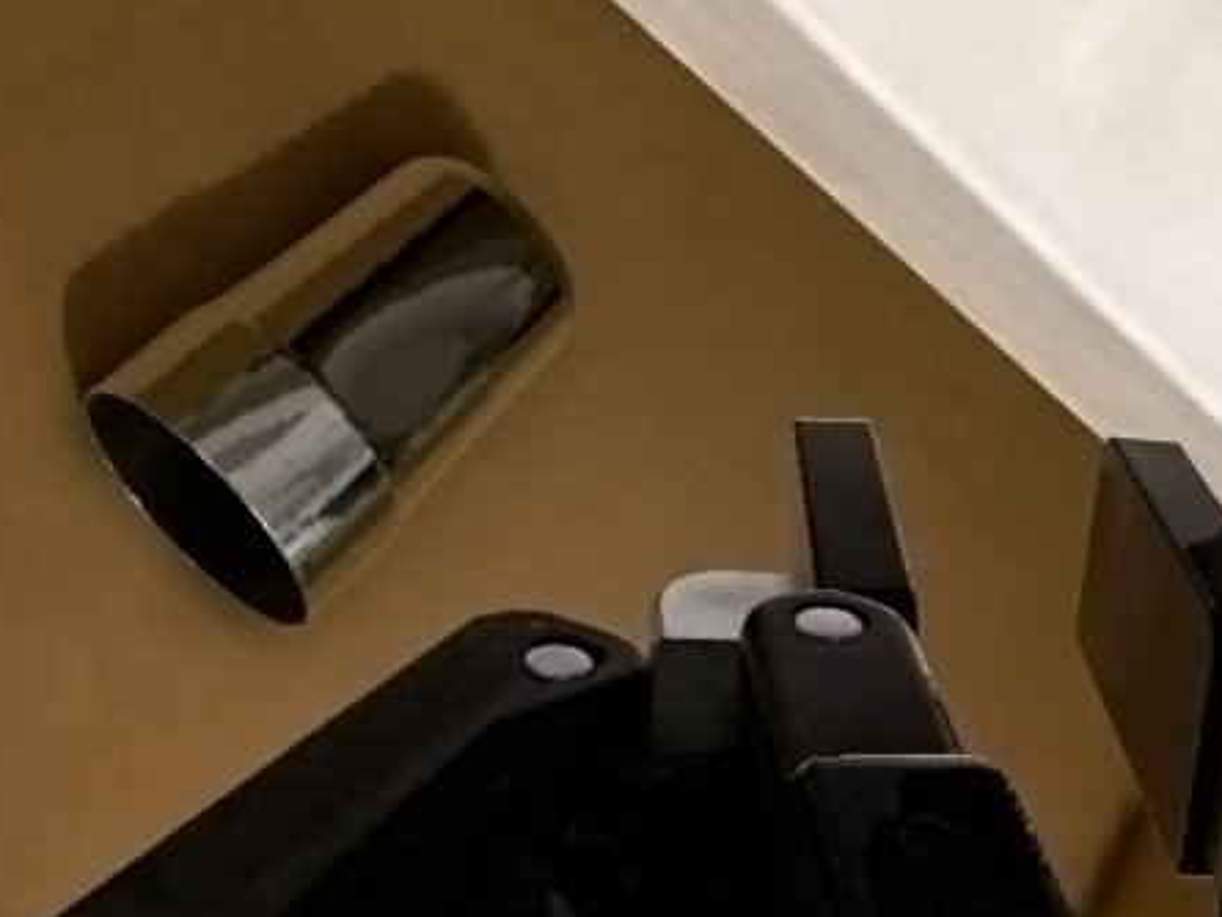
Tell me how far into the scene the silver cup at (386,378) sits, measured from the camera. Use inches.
15.3 in.
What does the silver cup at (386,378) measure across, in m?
0.060 m.
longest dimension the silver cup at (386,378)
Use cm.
11.4 cm.
